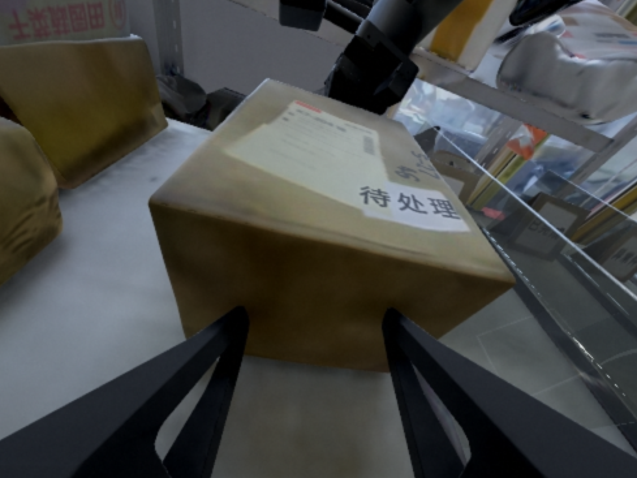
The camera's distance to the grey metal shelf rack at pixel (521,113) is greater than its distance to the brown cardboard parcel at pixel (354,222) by 0.328 m.
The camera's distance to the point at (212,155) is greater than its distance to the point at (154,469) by 0.039 m.
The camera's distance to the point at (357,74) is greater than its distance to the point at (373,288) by 0.132 m.
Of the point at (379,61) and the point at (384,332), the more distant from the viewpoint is the point at (379,61).
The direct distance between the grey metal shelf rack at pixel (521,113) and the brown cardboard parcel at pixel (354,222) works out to 0.526 m.
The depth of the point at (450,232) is 0.107 m.
